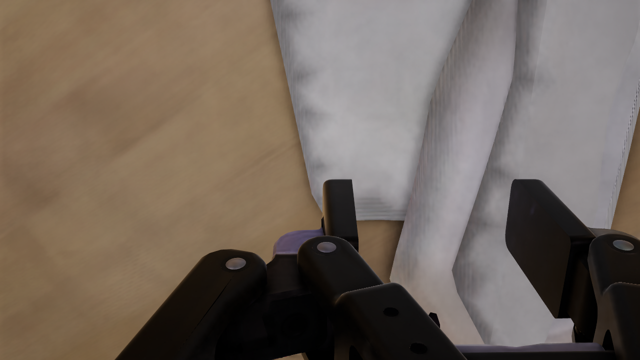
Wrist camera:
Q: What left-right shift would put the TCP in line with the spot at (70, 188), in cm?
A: left: 11.9 cm
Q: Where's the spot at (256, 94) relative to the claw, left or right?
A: left
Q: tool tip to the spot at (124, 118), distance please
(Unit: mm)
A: approx. 104 mm
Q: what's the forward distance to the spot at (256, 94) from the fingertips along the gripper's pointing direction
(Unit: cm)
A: approx. 3.7 cm
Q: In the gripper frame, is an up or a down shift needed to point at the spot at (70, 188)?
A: down
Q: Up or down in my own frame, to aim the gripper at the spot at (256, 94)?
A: up
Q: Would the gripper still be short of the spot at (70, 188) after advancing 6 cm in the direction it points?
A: no
